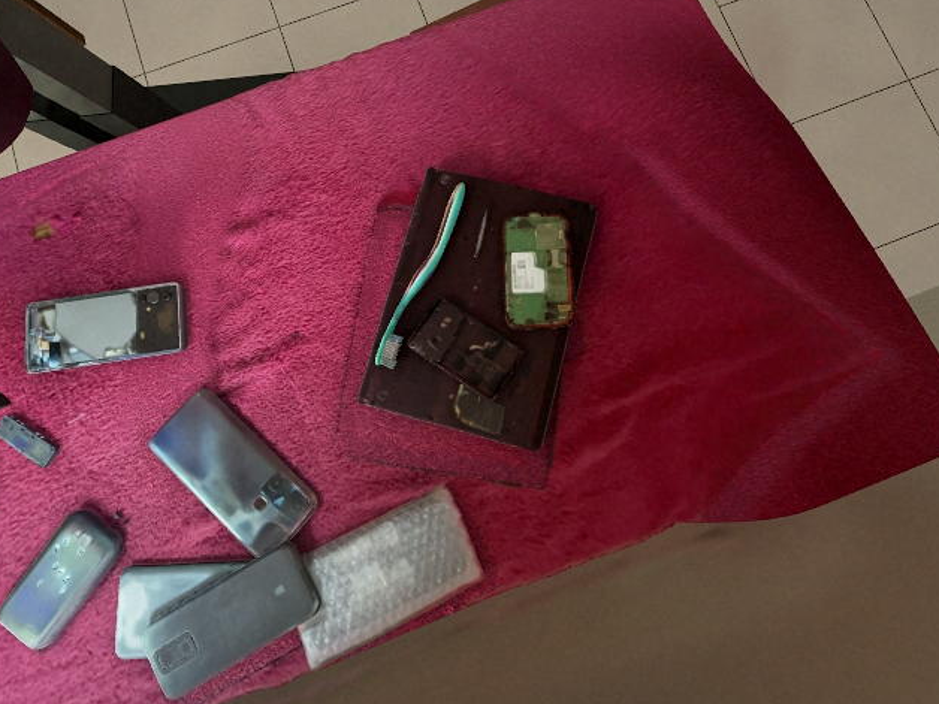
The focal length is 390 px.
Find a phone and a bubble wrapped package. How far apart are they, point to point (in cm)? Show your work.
Phone: pixel (187, 630), depth ~ 35.0 cm
Bubble wrapped package: pixel (388, 571), depth ~ 35.9 cm
Offset across the image ~ 18.3 cm
Depth offset = 35.9 - 35.0 = 0.9 cm
Straight-line distance = sqrt(offset across the image**2 + depth offset**2) = sqrt(18.3**2 + 0.9**2) = 18.3 cm
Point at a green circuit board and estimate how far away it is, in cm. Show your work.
Location: (525, 298)
Opposite edges: (533, 212), (541, 328)
Span in pixels = sqrt((541 - 533)**2 + (328 - 212)**2) = 116 px
Actual span ~ 11.1 cm
Distance from the camera = focal length * actual span / span in pixels = 390 * 11.1 / 116 = 37.3 cm
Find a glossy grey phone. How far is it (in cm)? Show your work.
Location: (208, 441)
Opposite edges: (172, 414), (294, 535)
Span in pixels = sqrt((294 - 172)**2 + (535 - 414)**2) = 172 px
Actual span ~ 16.9 cm
Distance from the camera = focal length * actual span / span in pixels = 390 * 16.9 / 172 = 38.3 cm
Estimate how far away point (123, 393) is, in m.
0.394
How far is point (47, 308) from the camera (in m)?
0.396
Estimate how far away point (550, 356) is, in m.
0.364
